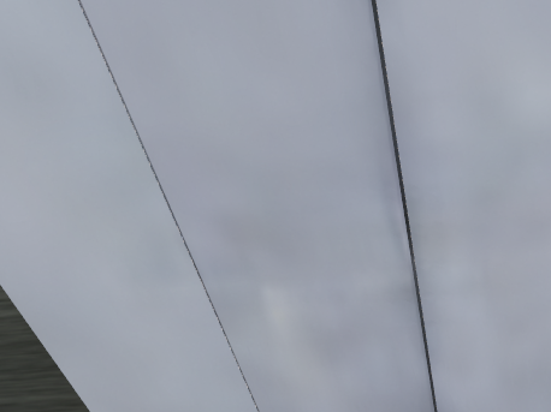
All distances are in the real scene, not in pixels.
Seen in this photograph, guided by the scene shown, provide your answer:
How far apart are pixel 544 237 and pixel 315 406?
28.58 inches

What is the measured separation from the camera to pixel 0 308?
2.80 meters

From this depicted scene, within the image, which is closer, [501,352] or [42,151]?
[42,151]

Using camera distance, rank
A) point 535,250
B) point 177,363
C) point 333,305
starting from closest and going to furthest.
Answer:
point 535,250 < point 333,305 < point 177,363

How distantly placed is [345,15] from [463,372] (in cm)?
97.0

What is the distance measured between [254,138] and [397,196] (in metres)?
0.27

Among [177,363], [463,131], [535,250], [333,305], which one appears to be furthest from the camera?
[177,363]

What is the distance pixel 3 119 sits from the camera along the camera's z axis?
55.30 inches

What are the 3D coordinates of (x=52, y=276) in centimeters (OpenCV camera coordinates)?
(-43.5, 13.8, 171.0)

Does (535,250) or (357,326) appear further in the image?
(357,326)

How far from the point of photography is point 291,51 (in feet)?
4.19

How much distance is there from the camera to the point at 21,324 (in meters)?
2.74

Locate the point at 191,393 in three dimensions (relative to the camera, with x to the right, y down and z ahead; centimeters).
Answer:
(-19.1, 42.8, 201.4)

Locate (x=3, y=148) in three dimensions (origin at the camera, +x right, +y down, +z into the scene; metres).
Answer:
(-0.452, -0.096, 1.453)

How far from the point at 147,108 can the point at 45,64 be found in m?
0.17

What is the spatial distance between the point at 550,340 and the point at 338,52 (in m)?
0.85

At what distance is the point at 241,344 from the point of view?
1.85m

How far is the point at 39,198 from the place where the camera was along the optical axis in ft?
5.06

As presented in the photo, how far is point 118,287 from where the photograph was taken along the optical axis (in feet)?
5.67

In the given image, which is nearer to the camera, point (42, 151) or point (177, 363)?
point (42, 151)

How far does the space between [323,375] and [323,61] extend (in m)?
0.87

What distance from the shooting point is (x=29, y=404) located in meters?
2.53

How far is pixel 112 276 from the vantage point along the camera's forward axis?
1.70 m
